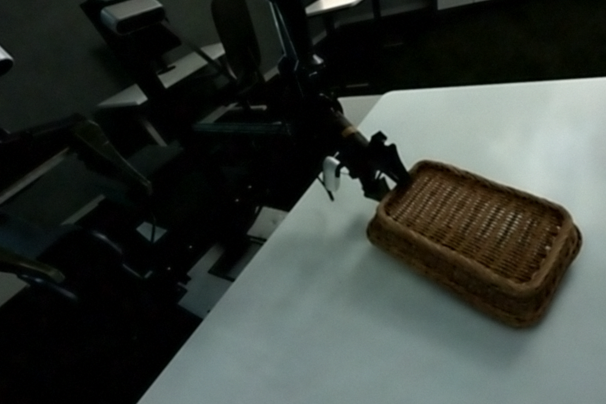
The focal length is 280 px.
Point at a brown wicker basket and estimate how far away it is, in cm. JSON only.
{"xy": [533, 289], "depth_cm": 35.4}
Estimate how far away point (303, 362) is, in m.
0.437
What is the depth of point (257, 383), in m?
0.434
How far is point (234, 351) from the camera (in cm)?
48.1
